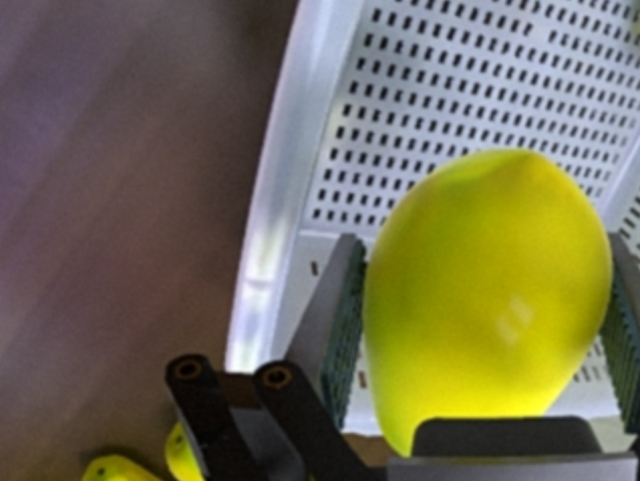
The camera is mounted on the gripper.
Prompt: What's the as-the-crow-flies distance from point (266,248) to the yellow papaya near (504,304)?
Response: ~9.2 centimeters

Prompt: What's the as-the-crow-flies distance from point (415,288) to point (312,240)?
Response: ~18.2 centimeters

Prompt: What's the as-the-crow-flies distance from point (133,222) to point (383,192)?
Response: ~12.8 centimeters

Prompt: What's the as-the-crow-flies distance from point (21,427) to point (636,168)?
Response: ~42.9 centimeters

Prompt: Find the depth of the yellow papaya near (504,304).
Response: ~14.3 centimeters

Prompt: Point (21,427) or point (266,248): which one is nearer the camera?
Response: point (266,248)

